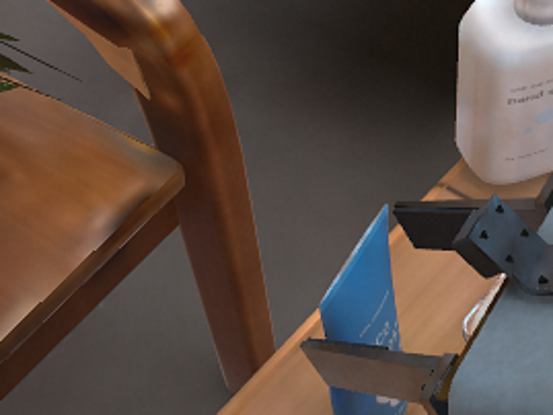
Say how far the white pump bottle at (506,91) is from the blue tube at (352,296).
about 201 millimeters
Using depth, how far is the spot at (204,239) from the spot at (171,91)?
about 193 millimeters
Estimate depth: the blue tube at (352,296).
about 662 millimeters
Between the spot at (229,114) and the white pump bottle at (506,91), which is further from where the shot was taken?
the spot at (229,114)
